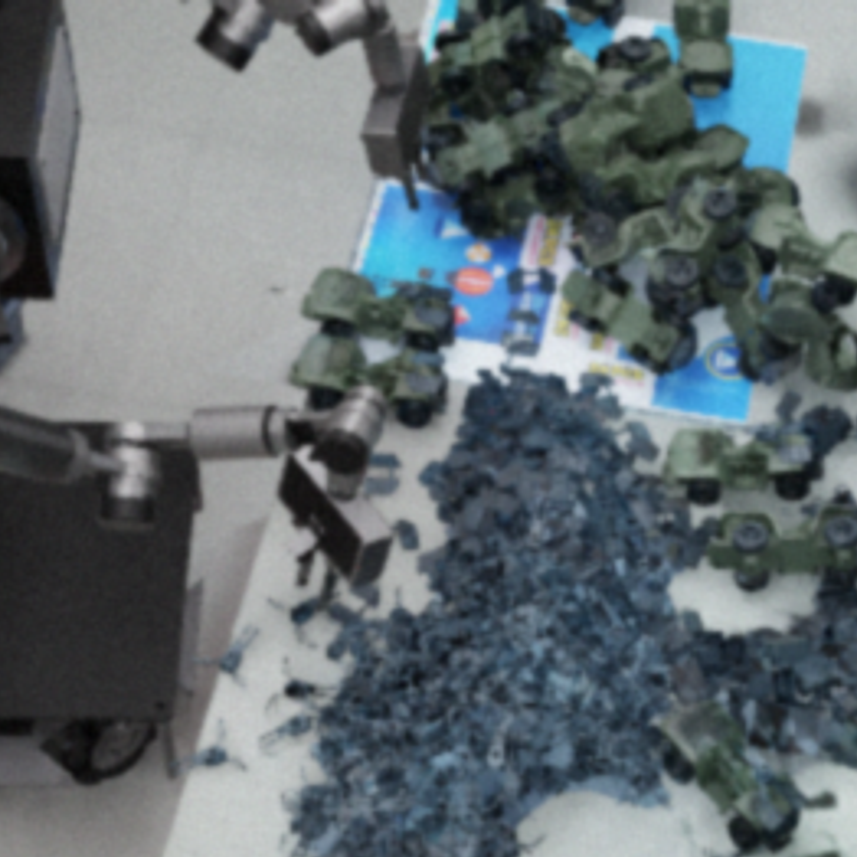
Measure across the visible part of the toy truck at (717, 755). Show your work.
Real span: about 19.3 cm
Edges: (675, 713), (794, 831)
Span in the image = sqrt((794 - 675)^2 + (831 - 713)^2) = 168 px
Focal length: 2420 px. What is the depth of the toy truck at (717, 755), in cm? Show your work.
Distance = focal length * real span / span in the image = 2420 * 19.3 / 168 = 278.0 cm
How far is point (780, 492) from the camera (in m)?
3.006
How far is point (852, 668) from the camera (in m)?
2.861
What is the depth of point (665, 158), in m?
3.172
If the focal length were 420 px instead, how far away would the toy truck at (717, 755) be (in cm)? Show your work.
Distance = focal length * real span / span in the image = 420 * 19.3 / 168 = 48.2 cm
